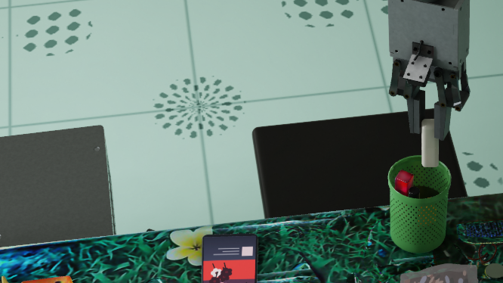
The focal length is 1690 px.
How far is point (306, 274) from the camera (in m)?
2.248
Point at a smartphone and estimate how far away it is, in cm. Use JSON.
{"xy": [239, 257], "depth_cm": 226.3}
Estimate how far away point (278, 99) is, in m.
3.590
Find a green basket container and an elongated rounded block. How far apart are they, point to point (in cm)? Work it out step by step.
Green basket container: pixel (403, 238), depth ≈ 225.0 cm
Elongated rounded block: pixel (430, 160), depth ≈ 218.7 cm
Gap in the image plane ≈ 10.8 cm
Depth gap = 225.0 - 218.7 = 6.3 cm
Straight-line distance = √(gap in the image plane² + depth gap²) = √(10.8² + 6.3²) = 12.5 cm
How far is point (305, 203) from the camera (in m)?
2.728
